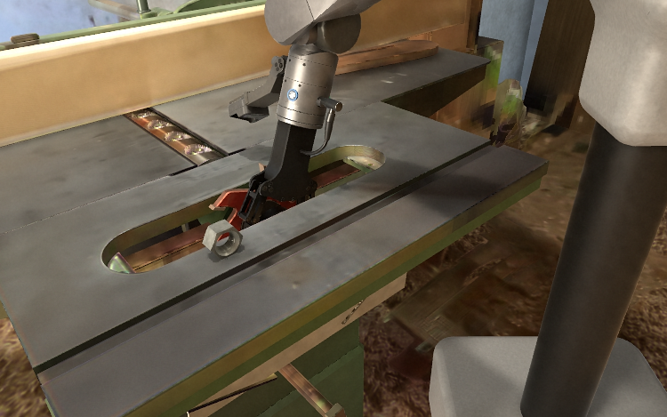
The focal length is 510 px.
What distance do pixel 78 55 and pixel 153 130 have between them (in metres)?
0.158

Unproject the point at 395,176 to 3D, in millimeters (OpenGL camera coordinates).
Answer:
(81, 42, -662)

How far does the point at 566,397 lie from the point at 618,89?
2.052ft

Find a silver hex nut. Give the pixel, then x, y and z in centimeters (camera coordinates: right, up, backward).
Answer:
[236, 236], at (-10.1, -2.9, -52.2)

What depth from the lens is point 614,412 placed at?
1117 mm

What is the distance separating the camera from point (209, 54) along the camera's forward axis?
0.940 m

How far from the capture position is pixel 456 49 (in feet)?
5.859

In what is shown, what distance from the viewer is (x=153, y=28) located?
2.836 feet

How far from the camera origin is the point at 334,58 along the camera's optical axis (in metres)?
0.566

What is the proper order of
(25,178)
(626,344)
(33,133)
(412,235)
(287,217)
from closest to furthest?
(412,235) → (287,217) → (25,178) → (33,133) → (626,344)

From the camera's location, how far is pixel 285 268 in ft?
1.656

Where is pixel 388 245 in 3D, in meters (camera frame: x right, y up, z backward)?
(0.058, -0.039, -0.533)

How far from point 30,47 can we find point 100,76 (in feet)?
0.336

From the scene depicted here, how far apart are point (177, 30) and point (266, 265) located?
0.555 metres

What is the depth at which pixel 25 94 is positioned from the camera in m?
0.767

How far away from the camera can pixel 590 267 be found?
0.840m

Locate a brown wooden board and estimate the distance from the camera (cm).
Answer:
[375,55], 108.5 cm

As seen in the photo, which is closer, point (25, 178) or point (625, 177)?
point (25, 178)

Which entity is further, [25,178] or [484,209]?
[25,178]
